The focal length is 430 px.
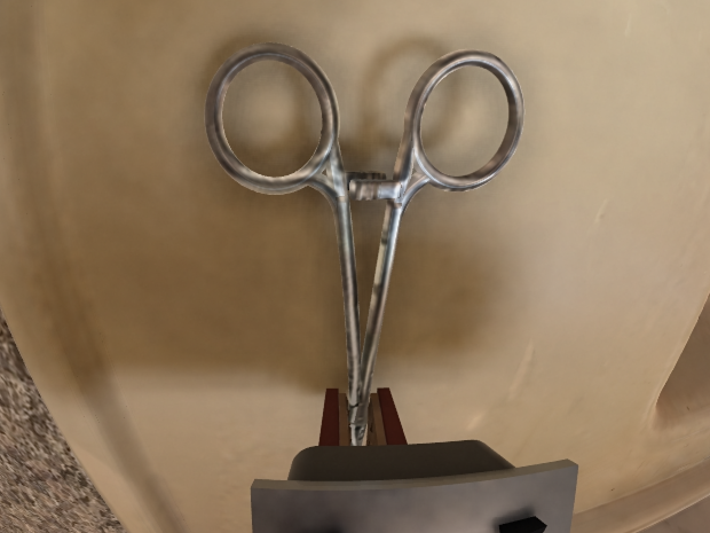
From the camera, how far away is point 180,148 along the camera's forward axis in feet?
0.326

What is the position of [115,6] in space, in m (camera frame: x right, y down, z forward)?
(-0.057, -0.062, 0.079)

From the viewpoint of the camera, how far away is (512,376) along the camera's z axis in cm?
15.6

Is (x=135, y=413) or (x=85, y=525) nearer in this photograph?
(x=135, y=413)

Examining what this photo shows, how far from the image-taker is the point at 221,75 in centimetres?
6.8

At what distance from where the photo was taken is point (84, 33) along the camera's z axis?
8.1 centimetres

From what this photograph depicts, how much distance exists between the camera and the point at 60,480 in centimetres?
15.2

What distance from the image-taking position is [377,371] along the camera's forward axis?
5.68 inches

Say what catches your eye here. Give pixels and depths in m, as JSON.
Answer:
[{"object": "silver ring handled forceps", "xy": [417, 157], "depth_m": 0.080}]

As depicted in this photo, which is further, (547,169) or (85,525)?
(85,525)

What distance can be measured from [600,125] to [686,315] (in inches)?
4.49

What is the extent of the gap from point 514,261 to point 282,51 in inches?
3.74

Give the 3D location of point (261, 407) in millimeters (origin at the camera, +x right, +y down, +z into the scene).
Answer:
(-33, 51, 147)

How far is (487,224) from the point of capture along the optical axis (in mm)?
121

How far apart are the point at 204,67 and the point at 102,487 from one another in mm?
168

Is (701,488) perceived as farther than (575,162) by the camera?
Yes

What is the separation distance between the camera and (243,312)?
126 millimetres

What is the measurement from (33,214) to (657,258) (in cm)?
20.8
